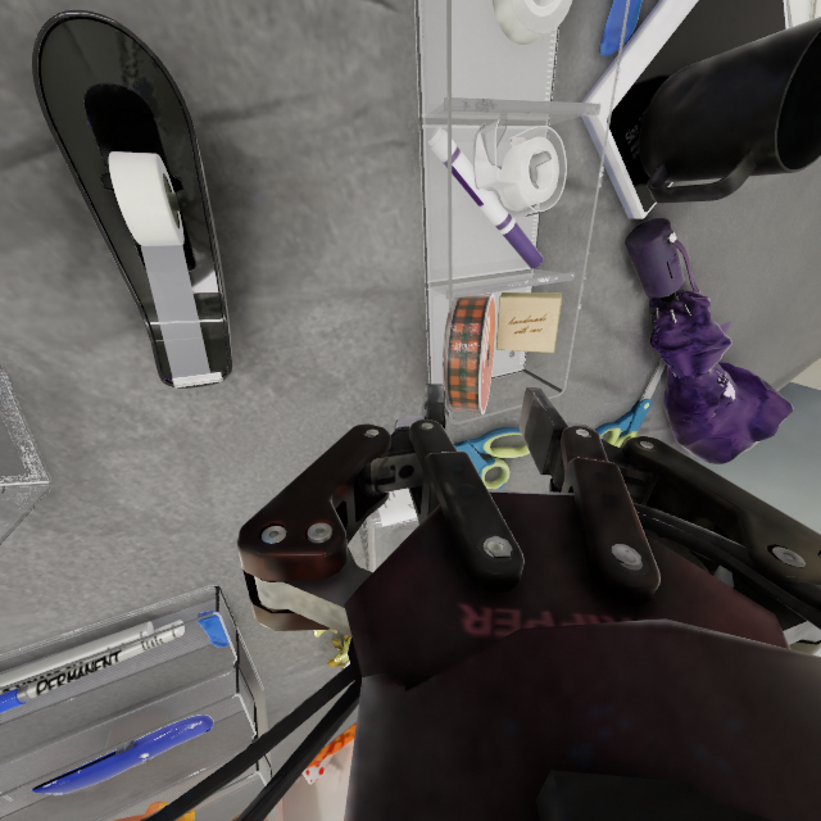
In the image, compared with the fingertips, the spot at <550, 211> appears higher.
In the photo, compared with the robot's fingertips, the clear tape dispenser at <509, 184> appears higher.
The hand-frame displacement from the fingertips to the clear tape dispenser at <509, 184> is 0.034 m right, 0.103 m up and 0.160 m forward.
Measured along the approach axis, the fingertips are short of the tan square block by 0.174 m.
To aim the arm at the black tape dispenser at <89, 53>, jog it 0.166 m left and 0.138 m up.
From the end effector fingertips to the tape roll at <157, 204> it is 0.183 m.
